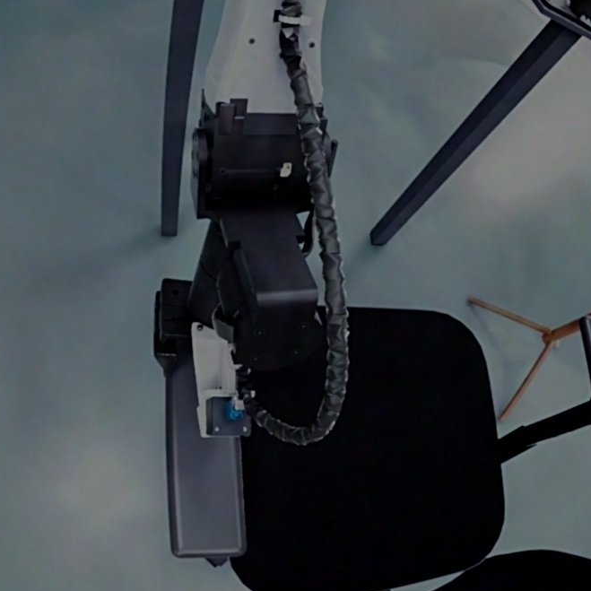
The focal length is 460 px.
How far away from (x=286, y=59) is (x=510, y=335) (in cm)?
141.0

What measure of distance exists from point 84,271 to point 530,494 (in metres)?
1.462

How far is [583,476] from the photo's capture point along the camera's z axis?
1278 mm

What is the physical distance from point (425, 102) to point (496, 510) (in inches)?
61.82

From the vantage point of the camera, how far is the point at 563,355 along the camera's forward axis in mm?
1435

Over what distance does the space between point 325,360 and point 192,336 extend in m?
0.387

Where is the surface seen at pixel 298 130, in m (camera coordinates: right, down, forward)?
(0.001, -0.095, 0.251)

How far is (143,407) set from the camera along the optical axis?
103.1 centimetres

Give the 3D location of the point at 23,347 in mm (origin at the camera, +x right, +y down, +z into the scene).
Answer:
(-680, 125, 997)

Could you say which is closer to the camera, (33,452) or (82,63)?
(33,452)

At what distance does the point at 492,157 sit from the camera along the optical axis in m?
1.705

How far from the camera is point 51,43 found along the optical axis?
4.432 feet

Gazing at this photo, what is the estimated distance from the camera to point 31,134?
1.204 metres

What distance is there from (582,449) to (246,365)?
1.544 meters

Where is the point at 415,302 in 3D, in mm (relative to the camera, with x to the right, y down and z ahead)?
(361, 21, 1338)

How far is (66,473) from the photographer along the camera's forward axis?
924 mm

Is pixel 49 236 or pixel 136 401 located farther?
pixel 49 236

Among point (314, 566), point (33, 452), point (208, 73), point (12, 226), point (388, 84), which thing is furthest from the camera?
point (388, 84)

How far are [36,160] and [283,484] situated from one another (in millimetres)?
1163

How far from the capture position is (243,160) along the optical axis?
0.254 m

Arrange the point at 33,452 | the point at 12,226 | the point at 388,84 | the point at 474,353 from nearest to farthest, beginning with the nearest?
the point at 474,353 < the point at 33,452 < the point at 12,226 < the point at 388,84

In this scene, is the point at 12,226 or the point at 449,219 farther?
the point at 449,219

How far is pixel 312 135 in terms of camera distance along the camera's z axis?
20.4cm
